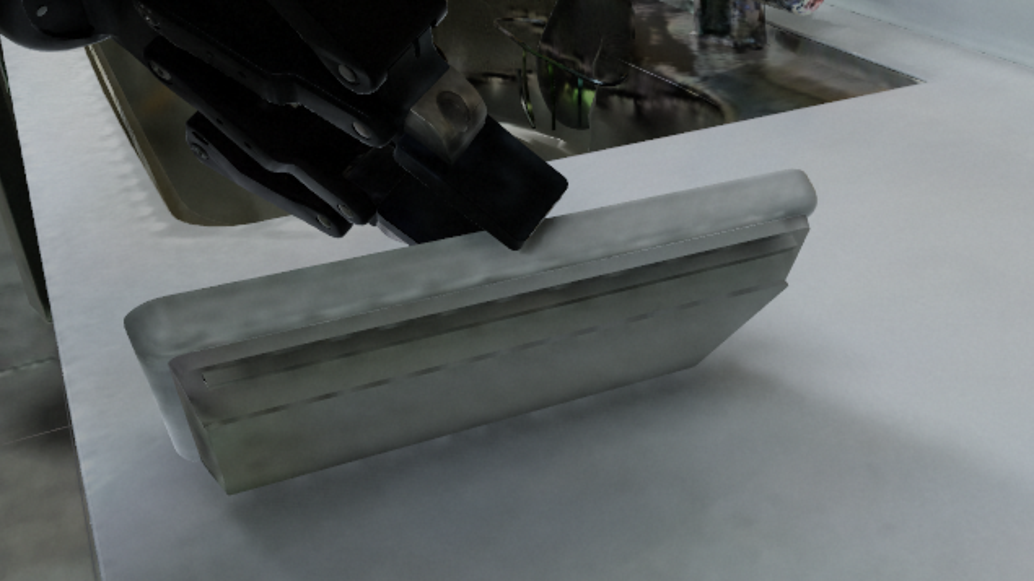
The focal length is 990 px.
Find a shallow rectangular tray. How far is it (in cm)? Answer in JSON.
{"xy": [492, 311], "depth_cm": 23.3}
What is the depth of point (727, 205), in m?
0.254
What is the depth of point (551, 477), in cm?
30.1
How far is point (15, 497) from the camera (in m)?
1.572
